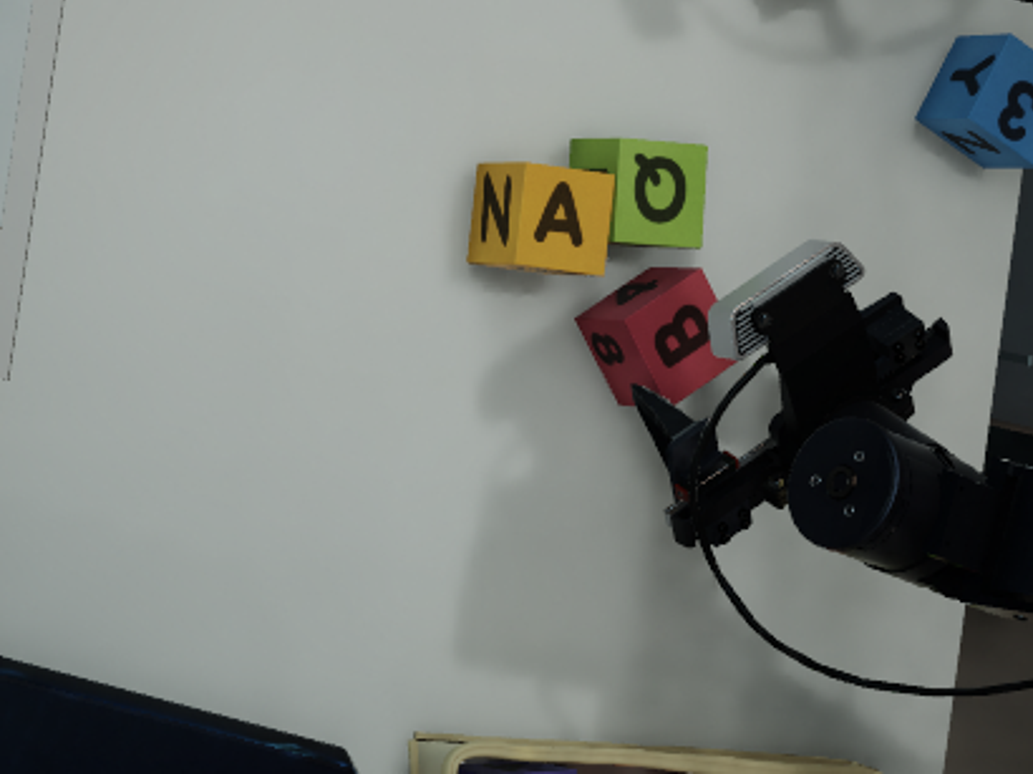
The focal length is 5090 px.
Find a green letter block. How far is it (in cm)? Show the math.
Location: (641, 197)
Opposite edges: (634, 246), (639, 139)
Size in the image = sqrt((639 - 634)^2 + (246 - 139)^2) = 107 px
Real size ≈ 5.2 cm
Depth = focal length * real size / size in the image = 5090 * 5.2 / 107 = 247.4 cm
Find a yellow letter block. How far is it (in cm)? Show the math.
Location: (558, 213)
Opposite edges: (471, 210), (609, 226)
Size in the image = sqrt((609 - 471)^2 + (226 - 210)^2) = 139 px
Real size ≈ 6.9 cm
Depth = focal length * real size / size in the image = 5090 * 6.9 / 139 = 252.7 cm
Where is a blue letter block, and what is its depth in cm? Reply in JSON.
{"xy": [993, 114], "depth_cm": 254.9}
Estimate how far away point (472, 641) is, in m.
2.470
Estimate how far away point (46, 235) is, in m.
2.354
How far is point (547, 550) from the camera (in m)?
2.489
